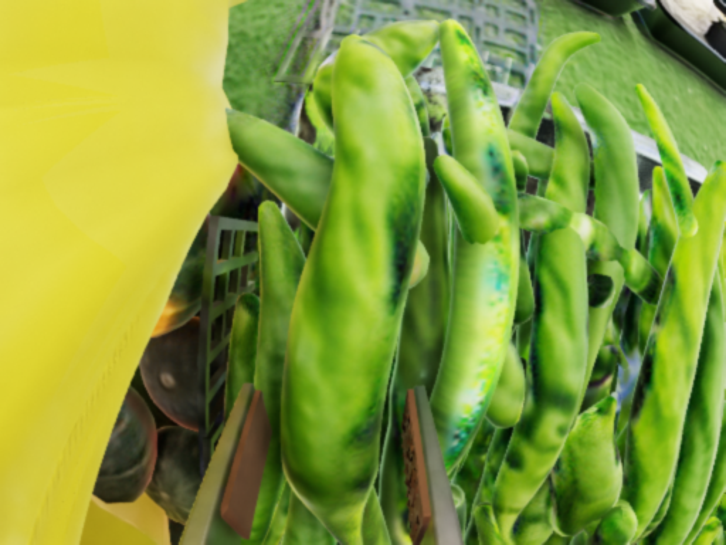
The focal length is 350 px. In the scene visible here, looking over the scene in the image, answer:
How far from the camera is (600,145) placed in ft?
0.450

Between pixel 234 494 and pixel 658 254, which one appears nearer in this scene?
pixel 234 494

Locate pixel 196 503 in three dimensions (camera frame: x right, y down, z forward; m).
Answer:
(-0.044, 0.060, 0.072)

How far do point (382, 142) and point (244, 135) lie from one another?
0.175 feet

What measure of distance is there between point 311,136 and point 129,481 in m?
0.241

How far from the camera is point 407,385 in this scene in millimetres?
136

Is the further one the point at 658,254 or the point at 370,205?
the point at 658,254

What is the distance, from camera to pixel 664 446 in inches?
4.64

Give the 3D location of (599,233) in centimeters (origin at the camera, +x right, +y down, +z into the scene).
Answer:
(10.9, -1.8, 13.7)

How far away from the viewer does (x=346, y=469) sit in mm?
101

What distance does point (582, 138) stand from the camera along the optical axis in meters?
0.154

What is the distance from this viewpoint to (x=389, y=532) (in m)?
0.140

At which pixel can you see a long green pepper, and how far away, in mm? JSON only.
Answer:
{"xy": [346, 328], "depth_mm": 97}

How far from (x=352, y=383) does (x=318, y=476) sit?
0.035m

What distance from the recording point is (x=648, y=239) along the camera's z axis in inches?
6.99

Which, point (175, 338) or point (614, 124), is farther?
point (175, 338)

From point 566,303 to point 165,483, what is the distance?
281 mm

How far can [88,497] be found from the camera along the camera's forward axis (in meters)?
0.038
